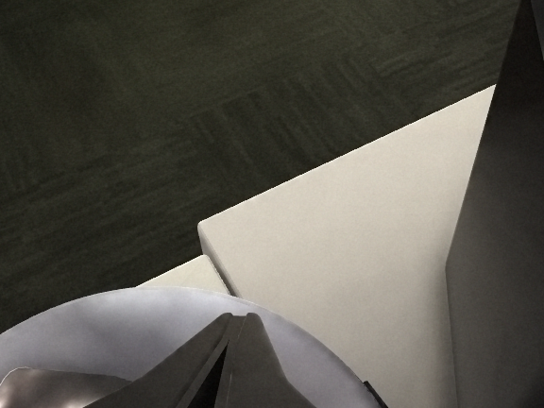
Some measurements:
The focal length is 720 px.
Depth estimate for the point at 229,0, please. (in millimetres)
I'd say 1962 millimetres.
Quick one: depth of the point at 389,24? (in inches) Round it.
Roughly 75 inches.
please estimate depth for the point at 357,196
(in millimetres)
Looks like 313 millimetres.
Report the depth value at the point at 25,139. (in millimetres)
Around 1707 millimetres.
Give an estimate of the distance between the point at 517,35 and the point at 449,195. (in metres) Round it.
About 0.14 metres, straight-line.
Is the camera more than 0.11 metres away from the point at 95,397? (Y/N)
Y.
